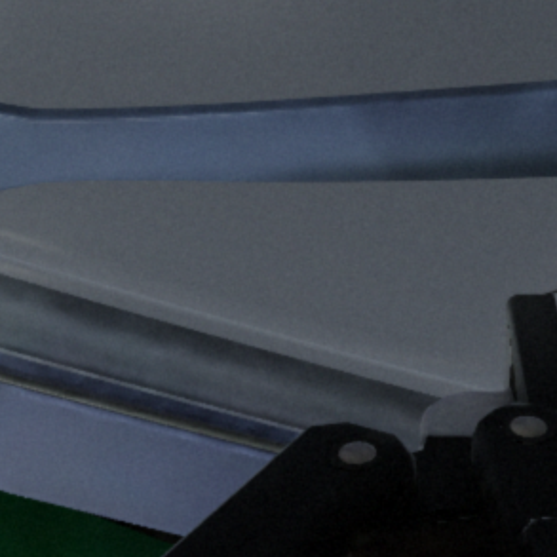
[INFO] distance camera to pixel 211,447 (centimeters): 19.4
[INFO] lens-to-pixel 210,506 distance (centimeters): 19.9
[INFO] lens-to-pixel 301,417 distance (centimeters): 18.8
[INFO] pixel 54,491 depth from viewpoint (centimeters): 19.8
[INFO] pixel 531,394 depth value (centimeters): 13.1
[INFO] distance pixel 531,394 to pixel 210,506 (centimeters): 8.4
